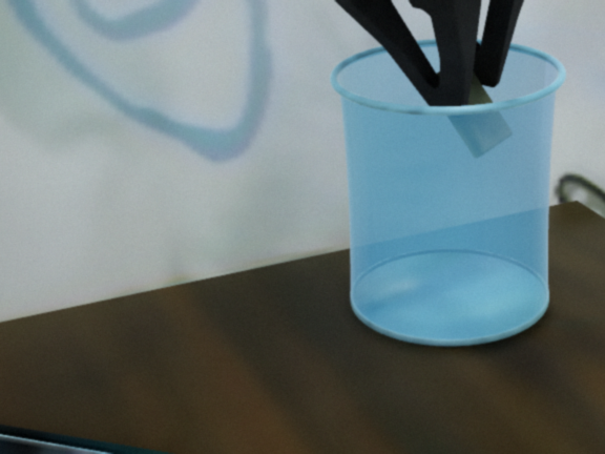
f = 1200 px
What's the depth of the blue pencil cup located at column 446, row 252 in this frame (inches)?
The camera is 17.3 in from the blue pencil cup located at column 446, row 252.
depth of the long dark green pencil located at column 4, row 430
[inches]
It's 16.1 in away.
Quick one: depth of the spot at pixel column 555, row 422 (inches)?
About 16.0 in.
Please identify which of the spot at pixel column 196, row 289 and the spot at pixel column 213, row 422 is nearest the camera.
It looks like the spot at pixel column 213, row 422 is nearer.
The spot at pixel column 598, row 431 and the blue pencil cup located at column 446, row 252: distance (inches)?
About 3.3 in apart.
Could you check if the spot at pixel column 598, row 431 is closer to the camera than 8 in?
nope
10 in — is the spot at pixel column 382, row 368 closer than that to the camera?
nope
